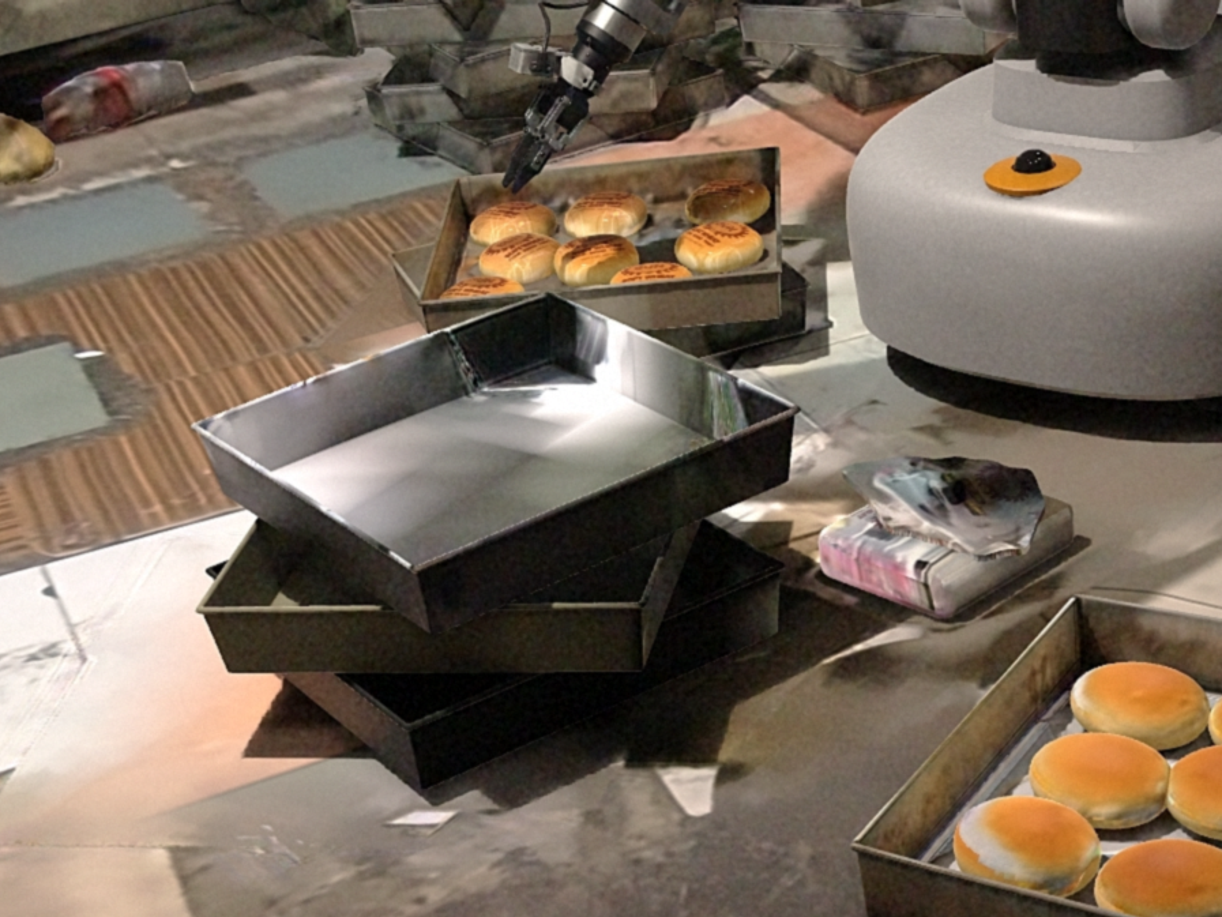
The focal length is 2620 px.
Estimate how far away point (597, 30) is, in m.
2.846
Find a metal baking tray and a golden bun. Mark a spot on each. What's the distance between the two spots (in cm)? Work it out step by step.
Metal baking tray: pixel (472, 410), depth ≈ 254.6 cm
Golden bun: pixel (1132, 778), depth ≈ 203.6 cm
Difference in the image plane ≈ 61.1 cm
Depth difference = 254.6 - 203.6 = 51.0 cm
Total distance = √(difference in the image plane² + depth difference²) = √(61.1² + 51.0²) = 79.6 cm
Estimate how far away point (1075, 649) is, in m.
2.247
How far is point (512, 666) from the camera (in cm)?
223.4
